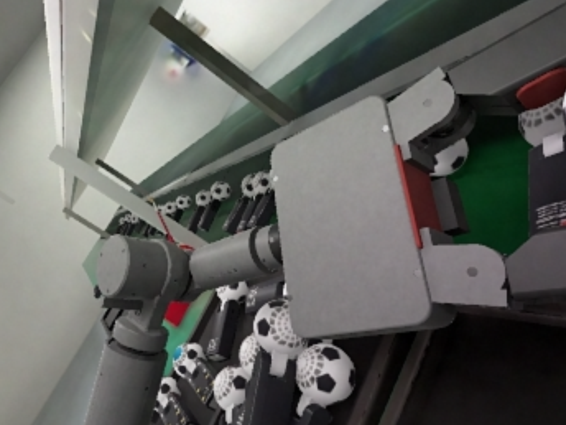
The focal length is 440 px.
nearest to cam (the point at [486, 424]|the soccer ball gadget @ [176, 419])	The point at [486, 424].
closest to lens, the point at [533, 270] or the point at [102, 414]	The point at [533, 270].
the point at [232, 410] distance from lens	58 cm.
